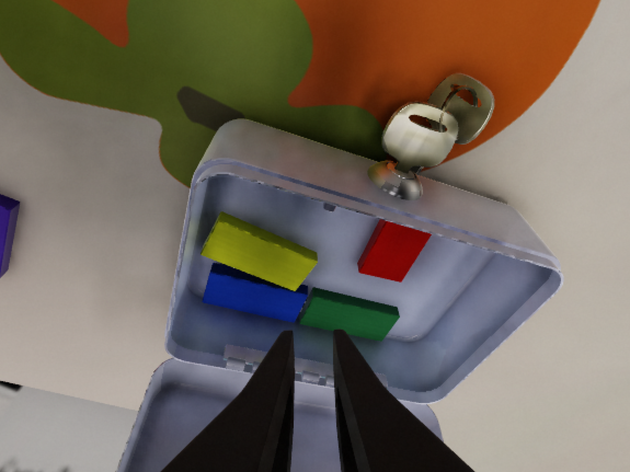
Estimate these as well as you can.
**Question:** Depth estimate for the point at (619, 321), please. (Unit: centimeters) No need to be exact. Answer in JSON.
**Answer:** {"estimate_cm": 20}

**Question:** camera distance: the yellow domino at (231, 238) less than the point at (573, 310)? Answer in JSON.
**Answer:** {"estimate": true}

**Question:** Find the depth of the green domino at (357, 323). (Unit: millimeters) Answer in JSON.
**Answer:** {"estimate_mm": 178}

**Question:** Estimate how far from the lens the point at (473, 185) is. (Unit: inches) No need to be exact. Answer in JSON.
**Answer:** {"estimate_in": 6}

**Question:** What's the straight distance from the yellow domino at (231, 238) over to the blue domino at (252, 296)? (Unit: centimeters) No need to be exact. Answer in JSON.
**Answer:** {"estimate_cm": 3}

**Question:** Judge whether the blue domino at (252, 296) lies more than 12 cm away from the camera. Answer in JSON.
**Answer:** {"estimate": true}

